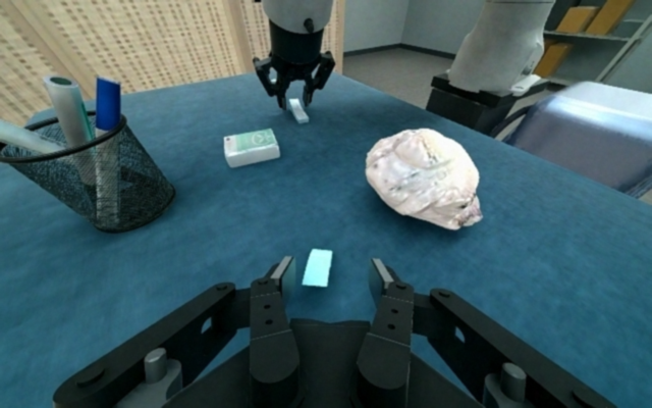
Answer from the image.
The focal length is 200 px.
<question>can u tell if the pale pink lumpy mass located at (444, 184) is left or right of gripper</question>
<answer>right</answer>
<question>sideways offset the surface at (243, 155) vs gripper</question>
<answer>Approximately 12.7 centimeters to the left.</answer>
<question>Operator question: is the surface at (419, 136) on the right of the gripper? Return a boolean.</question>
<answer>True</answer>
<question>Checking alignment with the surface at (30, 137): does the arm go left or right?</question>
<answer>It's left for the surface at (30, 137).</answer>
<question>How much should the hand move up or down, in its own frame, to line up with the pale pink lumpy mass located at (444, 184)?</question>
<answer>Move 6.3 centimeters up.</answer>
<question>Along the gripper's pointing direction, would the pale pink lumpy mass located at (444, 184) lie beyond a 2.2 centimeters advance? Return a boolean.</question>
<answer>True</answer>
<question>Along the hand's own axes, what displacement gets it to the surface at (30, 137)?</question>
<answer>Move 25.3 centimeters to the left, 10.2 centimeters up and 2.4 centimeters forward.</answer>
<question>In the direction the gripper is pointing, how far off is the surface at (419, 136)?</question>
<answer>Approx. 4.4 centimeters.</answer>
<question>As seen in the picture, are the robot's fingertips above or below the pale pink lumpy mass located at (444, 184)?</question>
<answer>The robot's fingertips appear below the pale pink lumpy mass located at (444, 184) in the picture.</answer>
